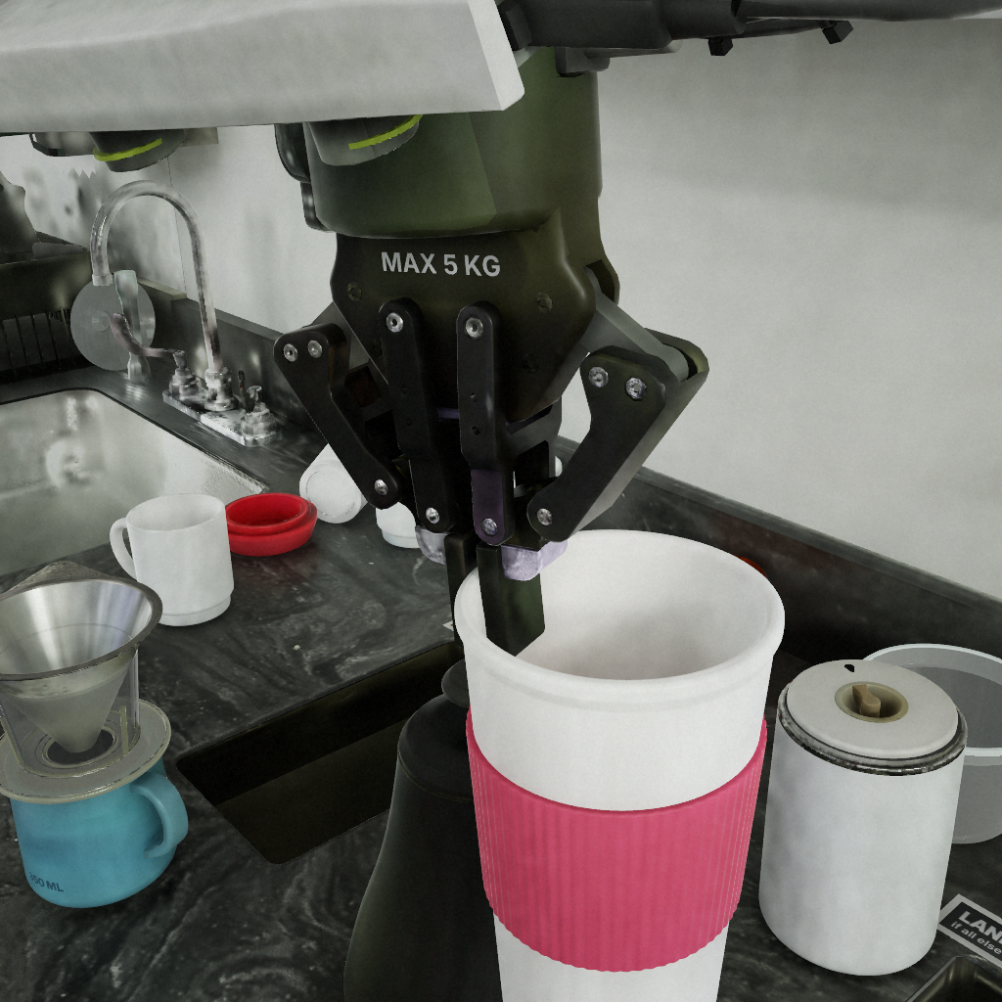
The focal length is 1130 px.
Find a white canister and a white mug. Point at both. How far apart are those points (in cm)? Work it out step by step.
White canister: at (877, 871), depth ≈ 55.1 cm
White mug: at (189, 594), depth ≈ 91.5 cm
Difference in the image plane ≈ 45.0 cm
Depth difference = 91.5 - 55.1 = 36.4 cm
Distance = √(difference in the image plane² + depth difference²) = √(45.0² + 36.4²) = 57.9 cm
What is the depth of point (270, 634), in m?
0.917
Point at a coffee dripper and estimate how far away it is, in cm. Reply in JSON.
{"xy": [89, 731], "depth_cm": 59.3}
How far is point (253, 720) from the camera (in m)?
0.806
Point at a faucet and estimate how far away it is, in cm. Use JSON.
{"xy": [100, 250], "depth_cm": 122.4}
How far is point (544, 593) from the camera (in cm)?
34.9
